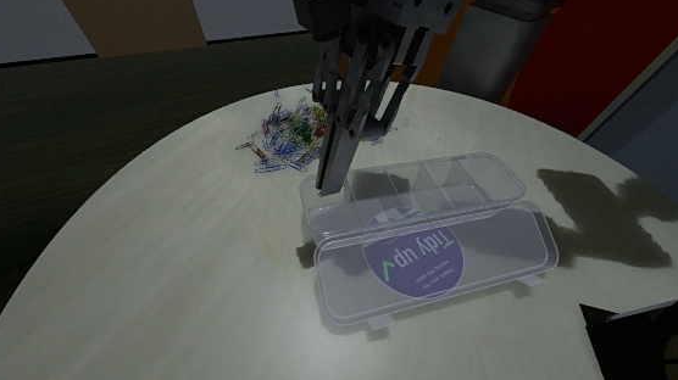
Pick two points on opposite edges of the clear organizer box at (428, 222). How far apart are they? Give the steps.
Real size ≈ 17.7 cm
Opposite edges: (416, 160), (444, 299)
Size in the image = sqrt((444 - 416)^2 + (299 - 160)^2) = 142 px
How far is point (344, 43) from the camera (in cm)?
15.7
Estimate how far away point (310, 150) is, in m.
0.406
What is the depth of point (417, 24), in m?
0.118
